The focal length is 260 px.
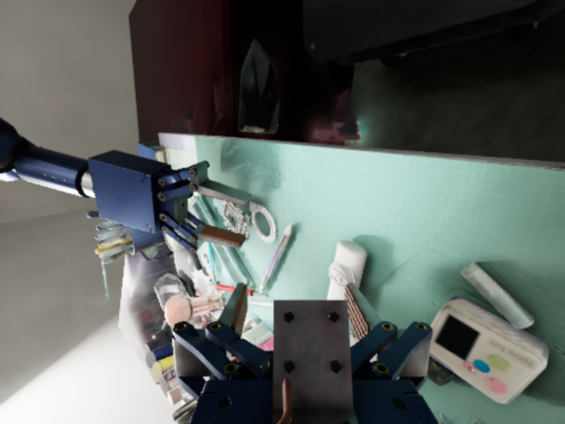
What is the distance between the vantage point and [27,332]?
749mm

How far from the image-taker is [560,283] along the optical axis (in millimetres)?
135

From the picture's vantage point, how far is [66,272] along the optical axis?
3.531ft

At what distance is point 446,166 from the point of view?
0.529 ft

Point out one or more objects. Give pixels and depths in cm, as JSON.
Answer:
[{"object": "pale cylinder", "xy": [481, 283], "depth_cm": 15.3}]

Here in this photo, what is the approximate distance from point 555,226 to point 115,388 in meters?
0.78

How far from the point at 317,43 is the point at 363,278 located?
605 mm

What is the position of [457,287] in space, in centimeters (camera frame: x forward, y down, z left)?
(17.3, 5.0, -11.6)

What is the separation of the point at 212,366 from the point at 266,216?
0.661ft

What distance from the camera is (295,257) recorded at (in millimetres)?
290

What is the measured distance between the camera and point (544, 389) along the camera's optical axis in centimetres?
15.1

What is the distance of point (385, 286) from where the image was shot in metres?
0.21

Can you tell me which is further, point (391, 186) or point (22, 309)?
point (22, 309)

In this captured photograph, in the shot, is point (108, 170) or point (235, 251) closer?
point (108, 170)

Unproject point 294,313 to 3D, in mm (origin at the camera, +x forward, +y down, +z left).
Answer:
(94, 37, -4)

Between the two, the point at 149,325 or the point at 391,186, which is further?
the point at 149,325

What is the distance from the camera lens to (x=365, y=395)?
0.309ft

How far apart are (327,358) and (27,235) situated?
80.29 inches
